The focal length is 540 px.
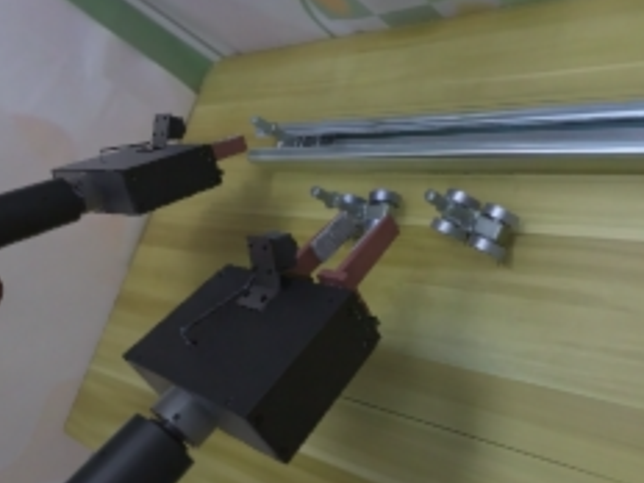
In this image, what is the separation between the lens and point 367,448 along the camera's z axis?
52.1 cm

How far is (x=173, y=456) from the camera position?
1.089 feet

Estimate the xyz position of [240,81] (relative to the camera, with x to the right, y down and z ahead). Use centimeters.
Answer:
(-11.2, -25.1, 86.1)

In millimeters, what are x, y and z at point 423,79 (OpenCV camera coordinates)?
(121, -191, 598)

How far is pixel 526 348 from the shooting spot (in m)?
0.433

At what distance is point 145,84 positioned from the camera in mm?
868

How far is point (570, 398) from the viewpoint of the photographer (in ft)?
1.306

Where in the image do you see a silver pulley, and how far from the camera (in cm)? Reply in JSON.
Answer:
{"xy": [489, 226], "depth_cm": 45.8}

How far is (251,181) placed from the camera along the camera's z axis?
30.06 inches

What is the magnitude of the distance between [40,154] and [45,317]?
215 millimetres

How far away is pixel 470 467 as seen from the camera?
1.460 feet

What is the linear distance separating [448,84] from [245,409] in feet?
1.349

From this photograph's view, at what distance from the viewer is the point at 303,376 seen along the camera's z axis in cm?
31.7

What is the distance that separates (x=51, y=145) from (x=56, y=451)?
40.7 centimetres

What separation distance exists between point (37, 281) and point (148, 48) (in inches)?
13.86

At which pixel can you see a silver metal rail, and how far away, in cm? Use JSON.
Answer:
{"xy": [634, 134], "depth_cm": 40.4}
